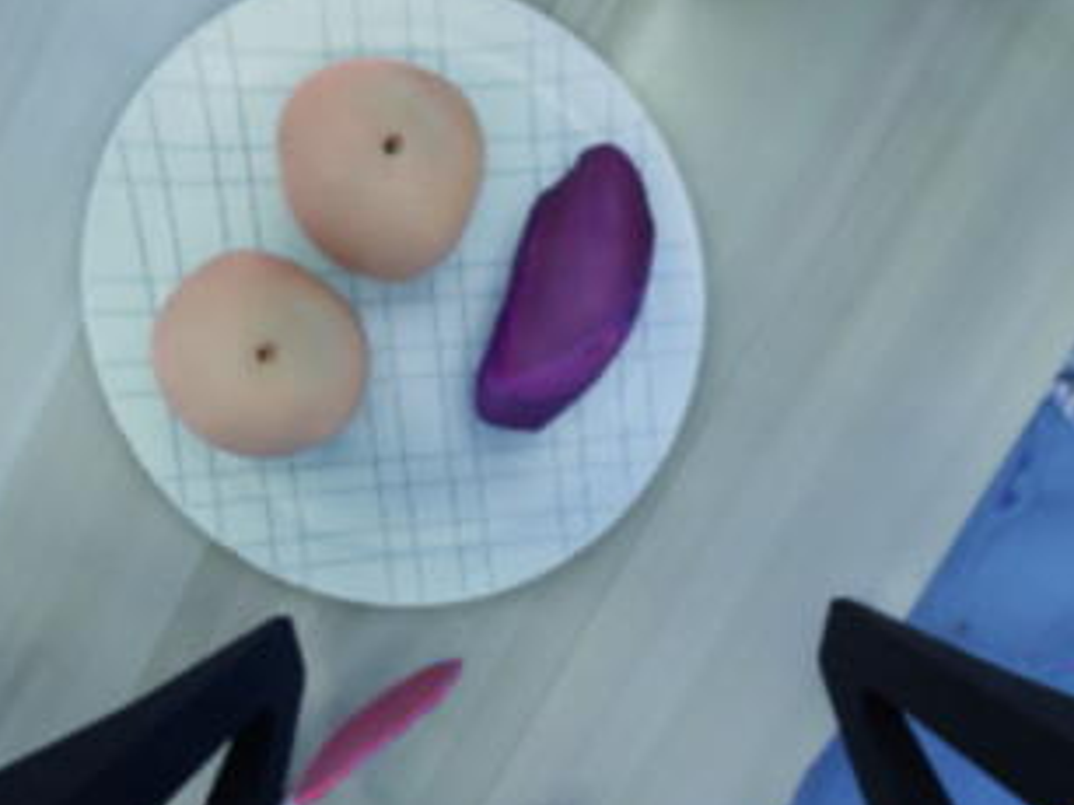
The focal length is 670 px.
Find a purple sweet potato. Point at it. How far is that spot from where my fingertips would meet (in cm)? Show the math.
Where the fingertips would meet: pixel (559, 636), depth ≈ 11.6 cm
Purple sweet potato: pixel (571, 316), depth ≈ 24.8 cm
Forward = object depth - fingertip depth = 24.8 - 11.6 = 13.2 cm
Right of the fingertips ≈ 1.3 cm
Down from the fingertips ≈ -8.8 cm
Straight-line distance = √(forward² + right² + down²) = √(13.2² + 1.3² + (-8.8)²) = 15.9 cm
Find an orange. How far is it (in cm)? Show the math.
Position in the image: (372, 131)
Edges: (277, 169), (486, 169)
Apparent span = 486 - 277 = 209 px
Actual span ≈ 7.1 cm
Distance from the camera = focal length · actual span / apparent span = 670 · 7.1 / 209 = 22.8 cm
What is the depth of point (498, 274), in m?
0.288
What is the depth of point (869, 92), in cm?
30.2
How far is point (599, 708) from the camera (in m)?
0.334
